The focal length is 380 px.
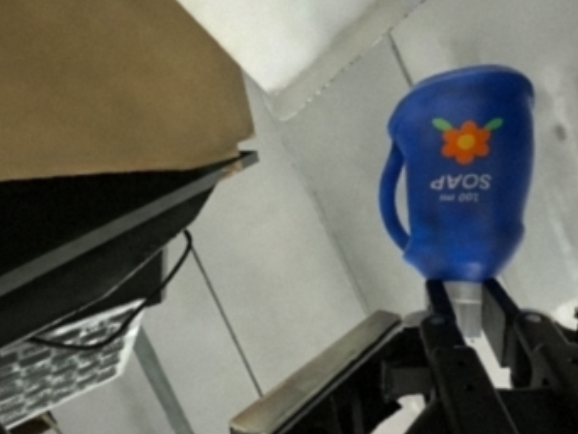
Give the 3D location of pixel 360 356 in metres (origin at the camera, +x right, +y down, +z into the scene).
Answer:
(0.020, 0.037, 0.095)

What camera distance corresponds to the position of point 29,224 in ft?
0.810

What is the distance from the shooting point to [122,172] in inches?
11.50

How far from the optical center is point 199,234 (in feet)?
2.973

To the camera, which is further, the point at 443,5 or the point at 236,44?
the point at 443,5

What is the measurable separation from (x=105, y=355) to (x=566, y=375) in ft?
1.466

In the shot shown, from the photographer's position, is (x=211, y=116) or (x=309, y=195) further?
(x=309, y=195)

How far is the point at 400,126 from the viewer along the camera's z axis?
17.7 cm

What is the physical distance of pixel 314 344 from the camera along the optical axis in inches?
37.08

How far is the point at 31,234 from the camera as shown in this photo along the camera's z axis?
0.243m

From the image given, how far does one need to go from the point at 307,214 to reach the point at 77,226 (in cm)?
90.0

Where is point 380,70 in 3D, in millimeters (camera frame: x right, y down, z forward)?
(247, -364, 953)

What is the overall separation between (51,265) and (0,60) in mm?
110

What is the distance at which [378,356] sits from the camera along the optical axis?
10.5 centimetres

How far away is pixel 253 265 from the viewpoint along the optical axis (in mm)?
949

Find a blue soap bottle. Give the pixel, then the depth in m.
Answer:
(456, 194), 0.147 m

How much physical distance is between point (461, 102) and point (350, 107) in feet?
3.015
